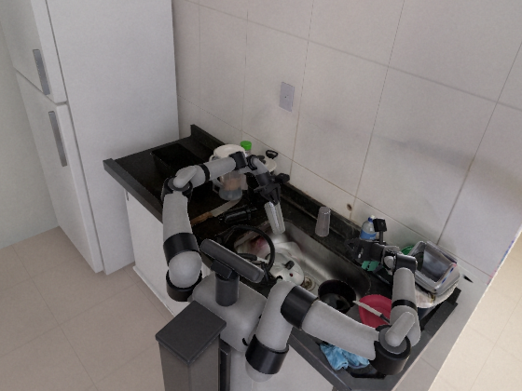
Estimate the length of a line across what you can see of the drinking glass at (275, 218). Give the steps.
True size: about 12.8 cm
Endpoints: (270, 202), (281, 233)
Size in pixels = sqrt((281 - 270)^2 + (233 - 202)^2) = 33 px
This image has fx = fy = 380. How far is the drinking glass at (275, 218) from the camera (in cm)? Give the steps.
Depth = focal length * true size / size in pixels = 380 * 12.8 / 33 = 147.4 cm
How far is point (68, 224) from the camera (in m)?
2.513
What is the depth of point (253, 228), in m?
1.657
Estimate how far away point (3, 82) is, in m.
2.204
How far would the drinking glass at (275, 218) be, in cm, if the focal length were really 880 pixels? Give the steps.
Depth = focal length * true size / size in pixels = 880 * 12.8 / 33 = 341.3 cm
